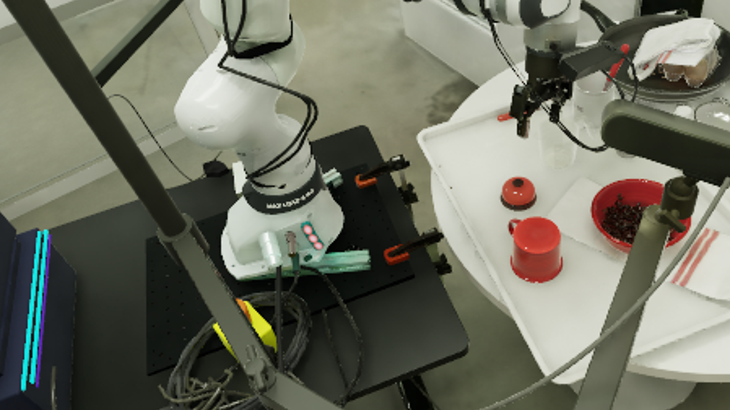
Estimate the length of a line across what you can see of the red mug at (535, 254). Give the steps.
Real size ≈ 11.4 cm
Endpoints: (533, 216), (538, 282)
Size in the image = √((538 - 533)² + (282 - 216)²) = 66 px
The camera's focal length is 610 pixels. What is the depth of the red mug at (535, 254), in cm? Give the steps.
Distance = focal length × real size / size in the image = 610 × 11.4 / 66 = 105.4 cm
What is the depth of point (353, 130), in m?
1.345
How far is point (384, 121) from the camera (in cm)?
261.4
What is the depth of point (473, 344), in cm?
179.7
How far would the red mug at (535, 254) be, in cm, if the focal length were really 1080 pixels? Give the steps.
Distance = focal length × real size / size in the image = 1080 × 11.4 / 66 = 186.5 cm
